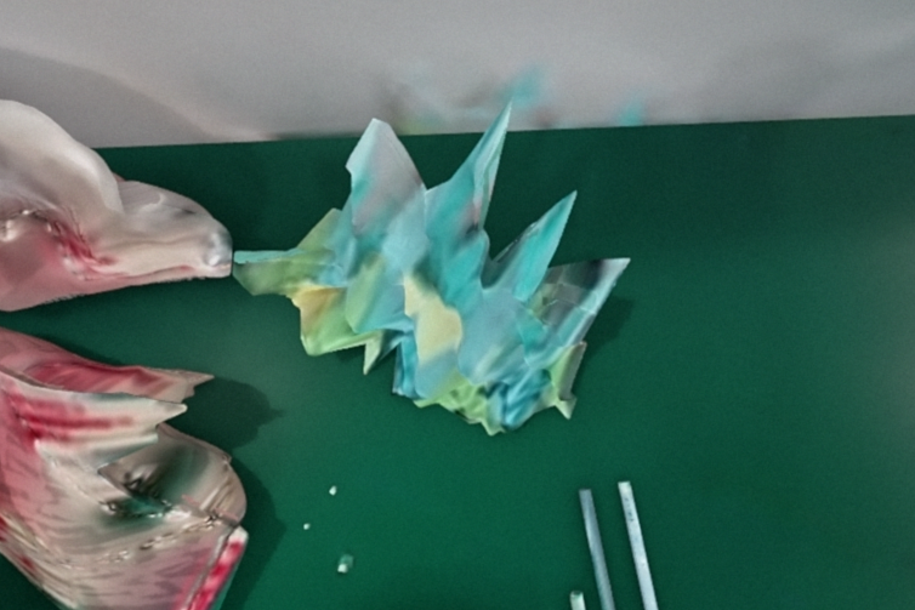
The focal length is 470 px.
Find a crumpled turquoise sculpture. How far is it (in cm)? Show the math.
Location: (379, 251)
Endpoints: (348, 160), (576, 397)
Span in pixels = √((576 − 348)² + (397 − 160)²) = 329 px
Physical span ≈ 20.7 cm
Distance from the camera = focal length × physical span / span in pixels = 470 × 20.7 / 329 = 29.6 cm
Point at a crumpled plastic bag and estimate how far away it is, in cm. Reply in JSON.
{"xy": [50, 475], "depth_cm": 22.3}
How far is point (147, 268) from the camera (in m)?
0.29
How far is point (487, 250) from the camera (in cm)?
27.2
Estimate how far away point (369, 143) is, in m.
0.27
